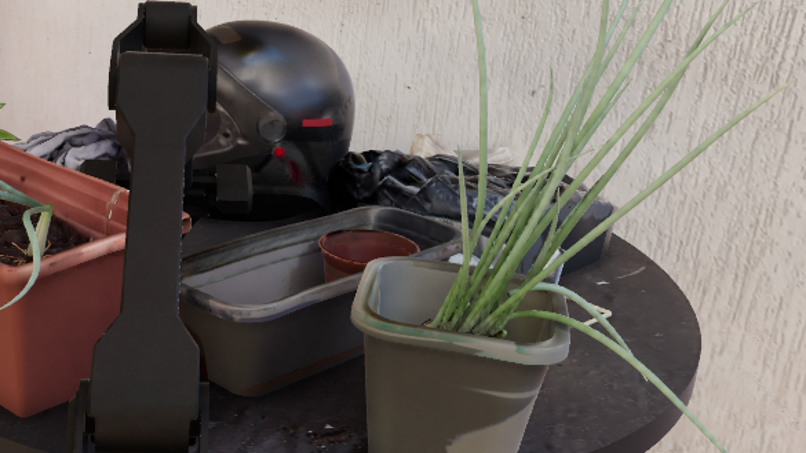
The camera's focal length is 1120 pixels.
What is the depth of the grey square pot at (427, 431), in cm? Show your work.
Real size ≈ 14.0 cm
Edges: (363, 338), (528, 418)
Size in the image = √((528 - 363)² + (418 - 338)²) = 183 px
Distance = focal length × real size / size in the image = 1120 × 14.0 / 183 = 85.7 cm
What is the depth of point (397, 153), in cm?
139.3
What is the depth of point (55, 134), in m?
1.533
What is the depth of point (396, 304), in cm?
97.5
